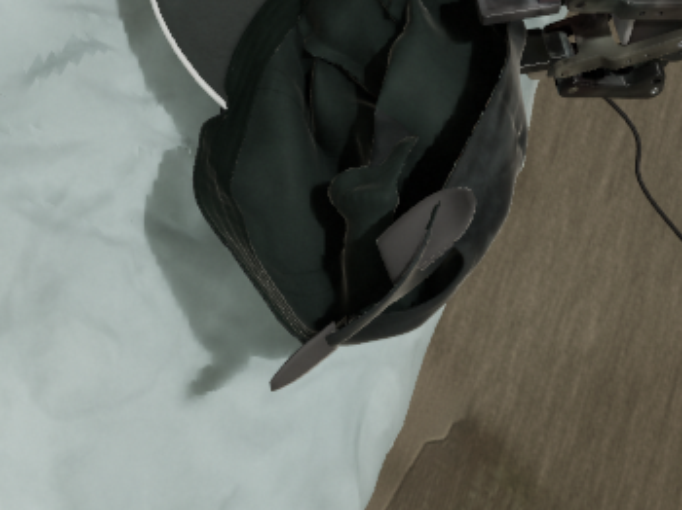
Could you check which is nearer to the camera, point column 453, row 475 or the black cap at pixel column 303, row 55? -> the black cap at pixel column 303, row 55
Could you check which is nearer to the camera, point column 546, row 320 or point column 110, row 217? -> point column 110, row 217
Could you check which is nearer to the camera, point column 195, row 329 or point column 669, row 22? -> point column 669, row 22
